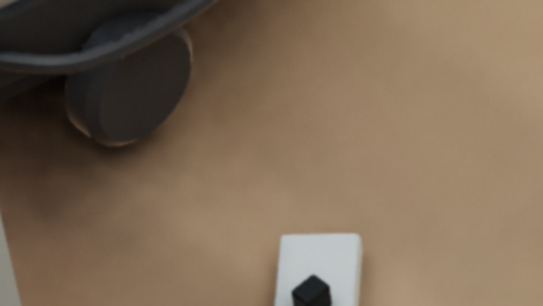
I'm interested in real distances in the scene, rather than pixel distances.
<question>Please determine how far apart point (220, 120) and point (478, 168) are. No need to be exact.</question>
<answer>0.3 meters.</answer>
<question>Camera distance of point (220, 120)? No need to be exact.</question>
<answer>3.9 meters.</answer>
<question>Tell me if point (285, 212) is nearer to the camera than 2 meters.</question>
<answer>No.</answer>
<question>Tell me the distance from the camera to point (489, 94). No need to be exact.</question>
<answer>3.9 meters.</answer>
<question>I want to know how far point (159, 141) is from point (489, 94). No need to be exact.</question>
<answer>0.3 meters.</answer>
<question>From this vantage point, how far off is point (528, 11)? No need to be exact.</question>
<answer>4.0 meters.</answer>
